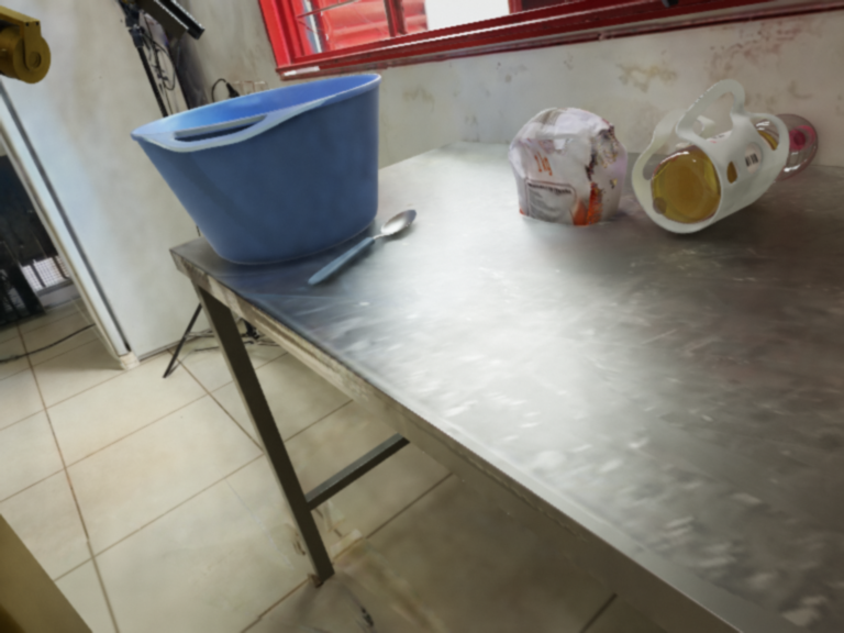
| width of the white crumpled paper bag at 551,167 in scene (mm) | 130 |
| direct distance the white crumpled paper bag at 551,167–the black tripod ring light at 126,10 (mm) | 1497 |
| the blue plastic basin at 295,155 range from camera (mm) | 616 |
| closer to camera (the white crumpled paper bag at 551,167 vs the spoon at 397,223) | white crumpled paper bag |
